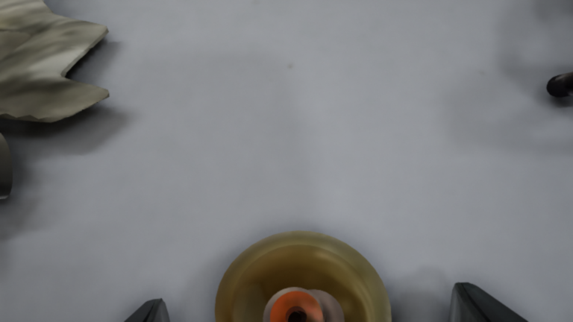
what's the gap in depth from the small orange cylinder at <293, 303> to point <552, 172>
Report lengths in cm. 3.0
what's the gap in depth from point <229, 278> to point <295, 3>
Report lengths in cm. 6.1
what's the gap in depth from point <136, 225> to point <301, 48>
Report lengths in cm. 2.6
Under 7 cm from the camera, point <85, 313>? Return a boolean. False
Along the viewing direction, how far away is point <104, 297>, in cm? 10.8
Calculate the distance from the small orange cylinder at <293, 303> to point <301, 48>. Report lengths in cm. 7.8
